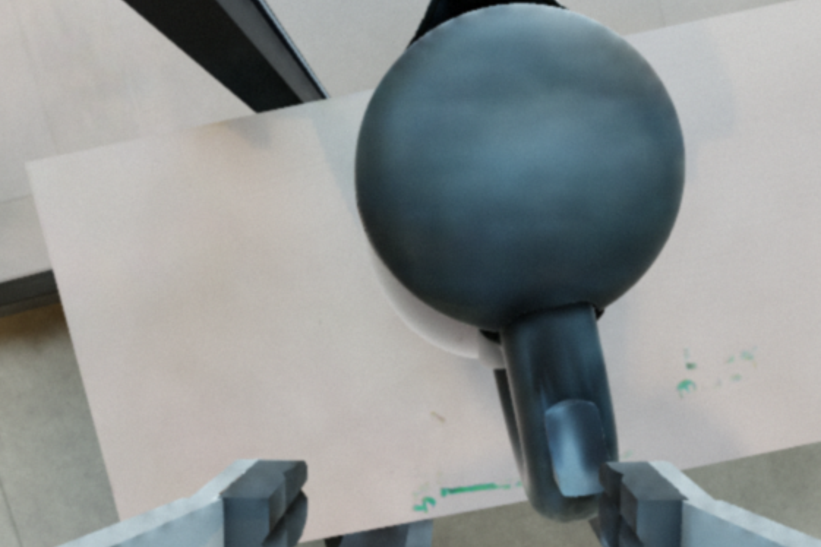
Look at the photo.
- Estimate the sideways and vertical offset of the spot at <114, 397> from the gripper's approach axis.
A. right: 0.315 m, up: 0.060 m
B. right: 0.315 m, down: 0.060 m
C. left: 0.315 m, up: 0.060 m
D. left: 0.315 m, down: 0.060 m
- D.
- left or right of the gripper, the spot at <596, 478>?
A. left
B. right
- B.
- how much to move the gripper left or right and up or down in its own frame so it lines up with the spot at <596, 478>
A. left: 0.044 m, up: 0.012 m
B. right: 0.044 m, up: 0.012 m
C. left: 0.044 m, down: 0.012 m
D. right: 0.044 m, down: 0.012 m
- D.
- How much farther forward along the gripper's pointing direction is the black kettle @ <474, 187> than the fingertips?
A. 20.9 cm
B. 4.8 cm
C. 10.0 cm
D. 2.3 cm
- D.
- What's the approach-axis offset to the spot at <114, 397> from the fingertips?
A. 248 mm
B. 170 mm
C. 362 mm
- A.
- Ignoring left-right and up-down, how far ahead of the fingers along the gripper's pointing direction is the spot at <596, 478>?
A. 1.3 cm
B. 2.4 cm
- B.
